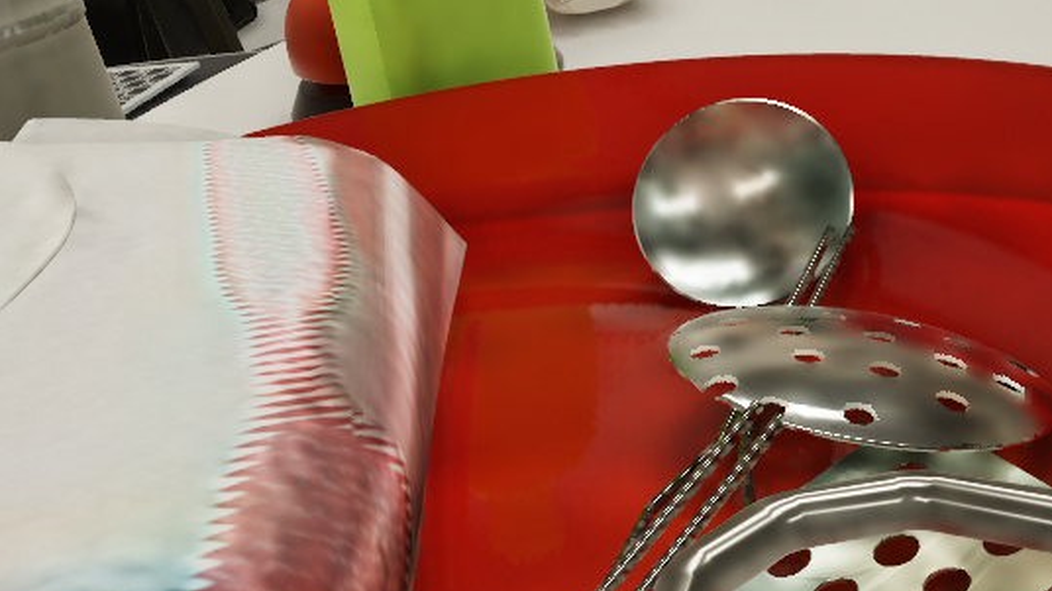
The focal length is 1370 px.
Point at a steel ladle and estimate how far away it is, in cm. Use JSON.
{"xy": [703, 232], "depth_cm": 21.7}
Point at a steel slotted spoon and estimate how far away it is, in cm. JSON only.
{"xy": [803, 387], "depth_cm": 15.2}
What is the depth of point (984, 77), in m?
0.22
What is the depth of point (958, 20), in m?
0.32
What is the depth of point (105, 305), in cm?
16.5
